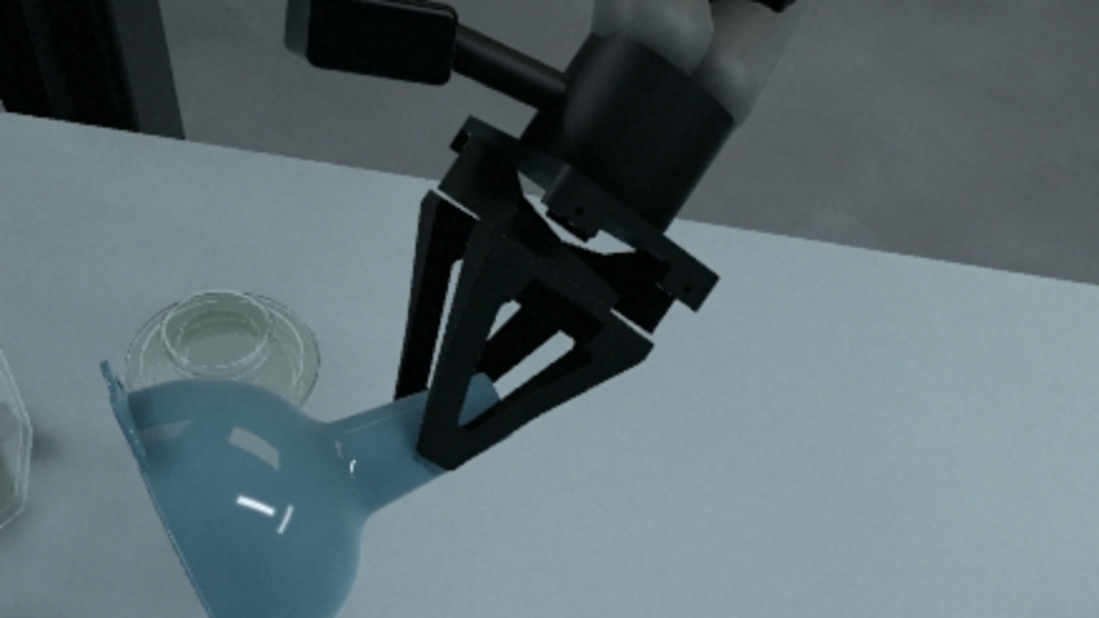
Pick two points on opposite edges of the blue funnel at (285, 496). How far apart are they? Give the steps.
Actual size ≈ 8.5 cm
Edges: (173, 545), (417, 439)
Apparent size = √((417 − 173)² + (545 − 439)²) = 266 px
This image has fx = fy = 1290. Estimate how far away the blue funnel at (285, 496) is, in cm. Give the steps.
Distance = focal length × actual size / apparent size = 1290 × 8.5 / 266 = 41.2 cm
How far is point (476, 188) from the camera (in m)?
0.41
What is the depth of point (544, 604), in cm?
63.8
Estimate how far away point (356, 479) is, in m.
0.41
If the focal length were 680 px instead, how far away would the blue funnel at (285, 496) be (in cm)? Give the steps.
Distance = focal length × actual size / apparent size = 680 × 8.5 / 266 = 21.7 cm
